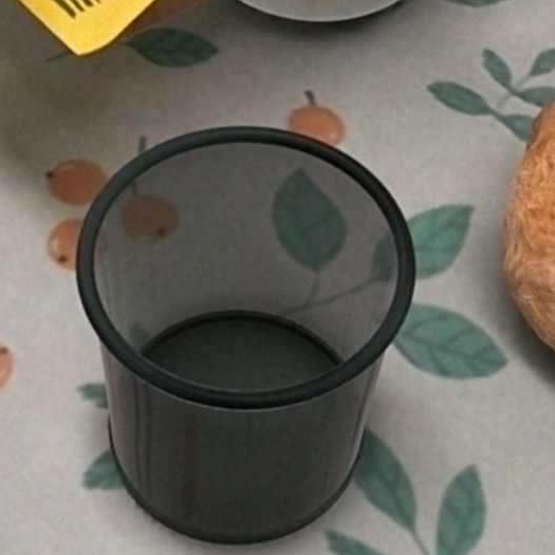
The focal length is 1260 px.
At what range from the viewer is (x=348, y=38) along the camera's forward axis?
52.3 cm

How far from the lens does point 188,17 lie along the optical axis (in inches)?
20.64

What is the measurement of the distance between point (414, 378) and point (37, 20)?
21.9cm

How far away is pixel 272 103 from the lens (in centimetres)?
50.1

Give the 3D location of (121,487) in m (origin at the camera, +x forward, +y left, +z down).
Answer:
(0.405, 0.050, 0.068)

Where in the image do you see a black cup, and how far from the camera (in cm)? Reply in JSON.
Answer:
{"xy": [196, 312], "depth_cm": 42.9}

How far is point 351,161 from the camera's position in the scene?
0.35 meters

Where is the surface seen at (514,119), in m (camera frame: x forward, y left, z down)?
(0.503, -0.095, -0.063)

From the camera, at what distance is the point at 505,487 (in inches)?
16.24

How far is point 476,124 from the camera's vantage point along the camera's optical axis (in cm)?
50.1

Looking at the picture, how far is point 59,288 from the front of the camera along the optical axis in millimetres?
446

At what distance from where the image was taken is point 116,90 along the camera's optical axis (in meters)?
0.50

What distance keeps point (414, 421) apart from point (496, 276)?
0.227ft
